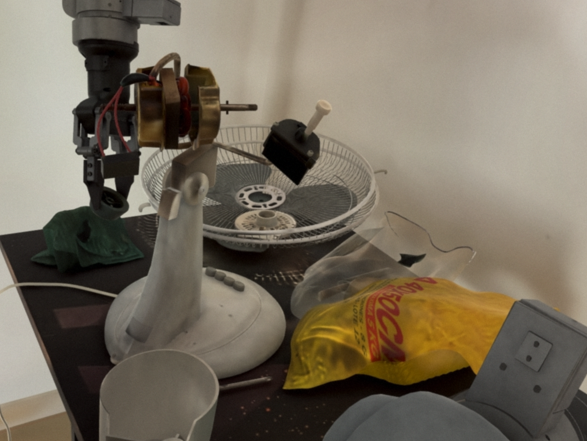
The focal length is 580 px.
the white wire fan grille located at (263, 208) z-depth (cm) = 103.4
the white fan stand located at (185, 315) z-depth (cm) = 70.0
the wire guard located at (220, 236) z-depth (cm) = 87.4
the yellow plastic bag located at (388, 333) z-depth (cm) = 68.7
the motor located at (178, 128) z-depth (cm) = 59.8
the green cloth located at (98, 242) z-depth (cm) = 88.3
